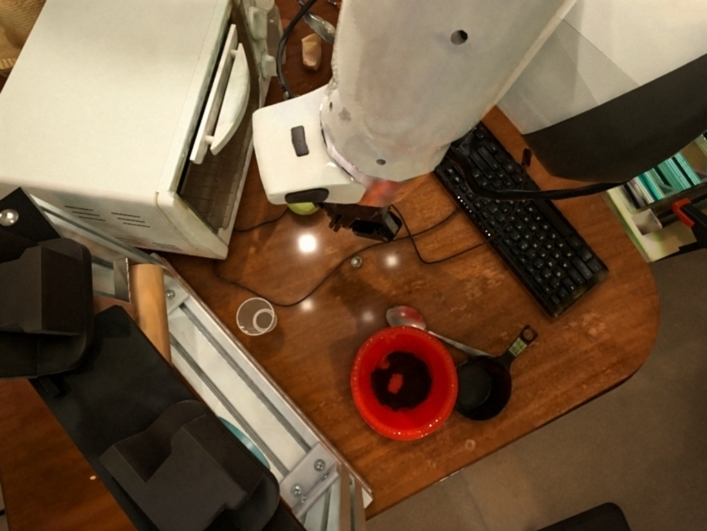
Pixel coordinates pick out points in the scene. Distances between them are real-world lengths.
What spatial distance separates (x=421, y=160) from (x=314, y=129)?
0.248ft

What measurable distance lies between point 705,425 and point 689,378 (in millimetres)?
165

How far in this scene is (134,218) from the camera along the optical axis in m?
0.380

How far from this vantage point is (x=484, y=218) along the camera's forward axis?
0.555 m

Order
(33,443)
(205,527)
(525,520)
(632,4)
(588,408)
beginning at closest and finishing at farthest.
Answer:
(632,4) < (205,527) < (33,443) < (525,520) < (588,408)

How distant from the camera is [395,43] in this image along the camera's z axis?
0.121m

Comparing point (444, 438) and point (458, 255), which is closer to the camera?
point (444, 438)

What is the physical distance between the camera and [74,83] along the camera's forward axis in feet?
1.248

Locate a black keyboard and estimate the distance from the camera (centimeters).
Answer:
(522, 244), 54.2 centimeters

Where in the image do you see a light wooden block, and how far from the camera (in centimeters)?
(309, 42), 62.5 centimeters

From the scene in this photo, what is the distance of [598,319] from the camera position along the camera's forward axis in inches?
21.25

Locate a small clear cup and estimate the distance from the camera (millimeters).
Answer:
(250, 317), 506 millimeters

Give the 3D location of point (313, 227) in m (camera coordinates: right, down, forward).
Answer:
(-0.067, -0.065, 0.562)

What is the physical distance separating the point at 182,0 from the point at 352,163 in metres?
0.401

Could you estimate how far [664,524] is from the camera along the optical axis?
114.8 cm

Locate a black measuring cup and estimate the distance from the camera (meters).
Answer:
(489, 375), 0.509 meters

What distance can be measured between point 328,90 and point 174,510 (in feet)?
0.844

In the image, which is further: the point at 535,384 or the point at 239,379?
the point at 535,384

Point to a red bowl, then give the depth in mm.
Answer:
(398,364), 505 mm

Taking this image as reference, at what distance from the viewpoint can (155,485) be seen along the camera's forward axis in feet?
0.624

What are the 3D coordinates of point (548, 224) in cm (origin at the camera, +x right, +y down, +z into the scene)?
(32.5, -6.8, 55.7)

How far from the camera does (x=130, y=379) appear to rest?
246 mm
